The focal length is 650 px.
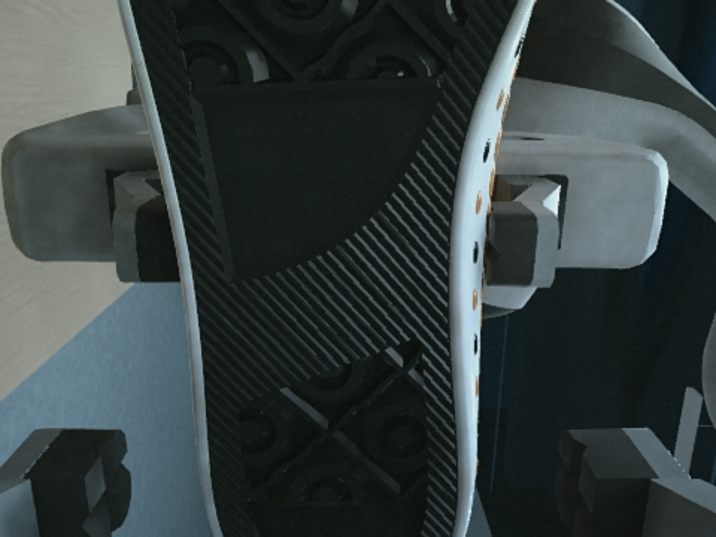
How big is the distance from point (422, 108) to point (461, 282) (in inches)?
1.36

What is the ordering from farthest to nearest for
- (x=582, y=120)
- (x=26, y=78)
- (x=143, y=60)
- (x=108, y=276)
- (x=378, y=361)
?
(x=108, y=276) → (x=26, y=78) → (x=582, y=120) → (x=378, y=361) → (x=143, y=60)

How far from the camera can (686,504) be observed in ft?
0.307

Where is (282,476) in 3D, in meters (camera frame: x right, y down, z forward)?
(-0.017, 0.046, 0.144)

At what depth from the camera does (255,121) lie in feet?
0.392

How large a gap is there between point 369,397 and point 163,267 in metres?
0.054

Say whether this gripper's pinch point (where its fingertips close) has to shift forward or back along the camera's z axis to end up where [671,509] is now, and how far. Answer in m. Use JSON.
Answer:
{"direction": "back", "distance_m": 0.024}

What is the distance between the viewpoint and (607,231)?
7.63 inches

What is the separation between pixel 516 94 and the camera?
1.021ft

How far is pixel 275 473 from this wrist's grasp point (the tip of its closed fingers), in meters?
0.028

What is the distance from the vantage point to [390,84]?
117 mm

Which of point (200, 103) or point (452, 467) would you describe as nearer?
point (200, 103)

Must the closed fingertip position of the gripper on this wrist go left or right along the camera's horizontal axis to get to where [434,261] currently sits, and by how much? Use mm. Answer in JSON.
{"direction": "right", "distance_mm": 18}

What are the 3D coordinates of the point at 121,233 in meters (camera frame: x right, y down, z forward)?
(-0.052, -0.008, 0.143)

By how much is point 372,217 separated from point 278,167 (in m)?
0.020

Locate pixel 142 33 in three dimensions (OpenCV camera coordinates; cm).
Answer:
(-3.8, -4.1, 11.4)

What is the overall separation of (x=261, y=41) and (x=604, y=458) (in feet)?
0.300

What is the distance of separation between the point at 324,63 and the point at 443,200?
0.110 ft

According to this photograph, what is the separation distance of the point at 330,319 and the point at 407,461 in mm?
37

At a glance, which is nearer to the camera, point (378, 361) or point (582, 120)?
point (378, 361)

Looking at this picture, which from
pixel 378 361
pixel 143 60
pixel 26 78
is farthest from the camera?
pixel 26 78

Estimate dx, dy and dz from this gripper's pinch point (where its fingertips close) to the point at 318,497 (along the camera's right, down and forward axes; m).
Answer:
(-0.006, 0.016, 0.024)

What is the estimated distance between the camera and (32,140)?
0.617 ft

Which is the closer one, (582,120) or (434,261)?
(434,261)

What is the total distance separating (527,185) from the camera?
17.8 centimetres

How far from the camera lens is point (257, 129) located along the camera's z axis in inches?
4.72

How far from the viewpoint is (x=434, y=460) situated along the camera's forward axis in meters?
0.140
